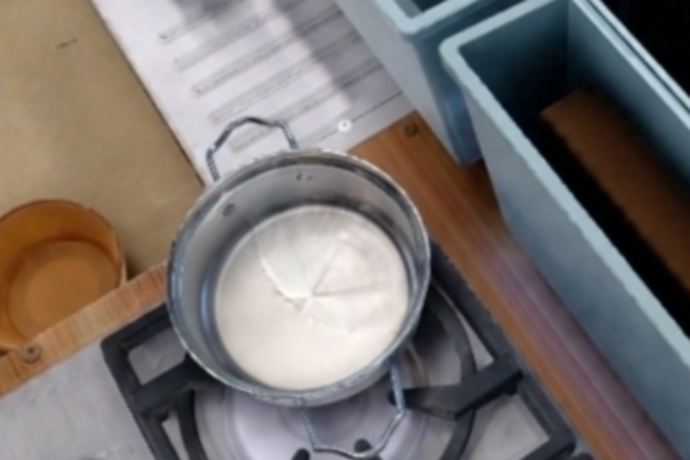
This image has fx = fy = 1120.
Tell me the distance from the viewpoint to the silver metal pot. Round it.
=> Looks like 17 inches.
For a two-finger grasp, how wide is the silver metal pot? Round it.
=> I'd estimate 4 inches.
